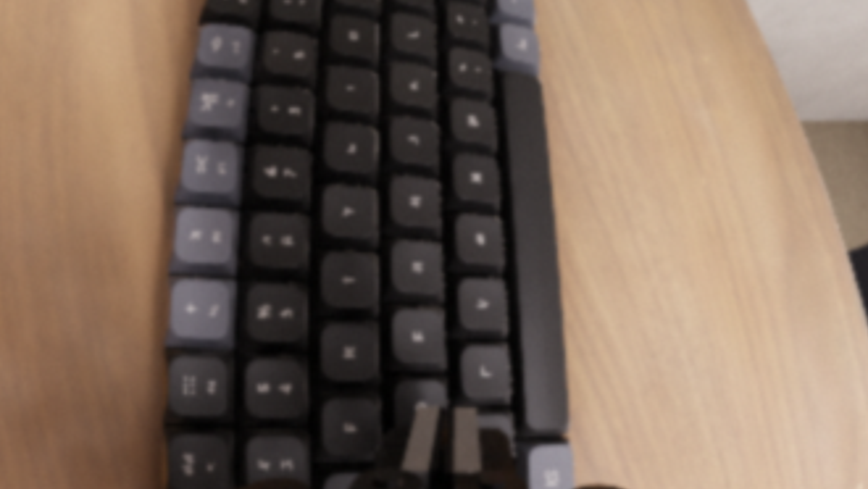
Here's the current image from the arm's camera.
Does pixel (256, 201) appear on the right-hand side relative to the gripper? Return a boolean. False
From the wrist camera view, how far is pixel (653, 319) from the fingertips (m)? 0.113 m
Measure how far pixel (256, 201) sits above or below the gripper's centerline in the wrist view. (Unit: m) 0.057 m up
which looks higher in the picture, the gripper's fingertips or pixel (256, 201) Pixel (256, 201)
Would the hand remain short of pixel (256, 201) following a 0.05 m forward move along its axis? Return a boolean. False
